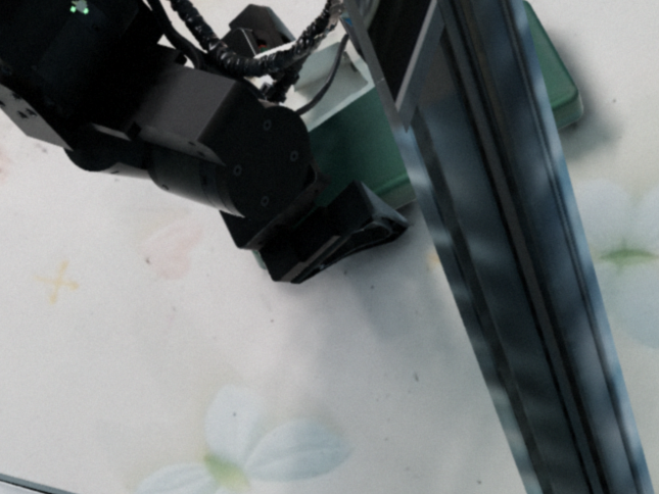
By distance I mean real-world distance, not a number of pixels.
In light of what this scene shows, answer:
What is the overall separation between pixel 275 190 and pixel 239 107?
0.171 feet

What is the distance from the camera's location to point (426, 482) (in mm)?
1620

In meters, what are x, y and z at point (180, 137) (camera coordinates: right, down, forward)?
(-0.070, -0.052, 1.476)

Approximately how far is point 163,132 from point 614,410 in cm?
42.6

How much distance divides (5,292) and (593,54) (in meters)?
0.34

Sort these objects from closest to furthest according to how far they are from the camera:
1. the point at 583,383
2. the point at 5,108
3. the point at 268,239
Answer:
the point at 583,383, the point at 5,108, the point at 268,239

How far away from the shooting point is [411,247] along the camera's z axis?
5.506ft

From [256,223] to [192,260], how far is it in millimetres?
98

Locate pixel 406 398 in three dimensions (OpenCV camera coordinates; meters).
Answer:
(0.040, 0.079, 1.642)

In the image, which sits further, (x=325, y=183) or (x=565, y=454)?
(x=325, y=183)

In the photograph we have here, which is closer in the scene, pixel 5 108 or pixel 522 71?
pixel 522 71

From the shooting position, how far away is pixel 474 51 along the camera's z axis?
32.32 inches

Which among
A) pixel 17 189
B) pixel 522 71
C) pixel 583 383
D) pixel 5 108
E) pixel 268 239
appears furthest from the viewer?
pixel 17 189

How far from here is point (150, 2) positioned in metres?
1.52

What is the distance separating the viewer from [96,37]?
149.3 centimetres

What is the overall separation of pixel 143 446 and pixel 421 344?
0.16 metres

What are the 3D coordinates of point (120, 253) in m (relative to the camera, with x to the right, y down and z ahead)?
(-0.114, 0.004, 1.710)

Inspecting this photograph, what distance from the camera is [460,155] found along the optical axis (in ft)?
2.90

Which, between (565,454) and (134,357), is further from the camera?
(134,357)

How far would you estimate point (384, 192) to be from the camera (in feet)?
5.47

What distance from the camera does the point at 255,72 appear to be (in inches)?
57.71

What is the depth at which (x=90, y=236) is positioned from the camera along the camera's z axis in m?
1.72

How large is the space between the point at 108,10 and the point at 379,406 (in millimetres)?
279
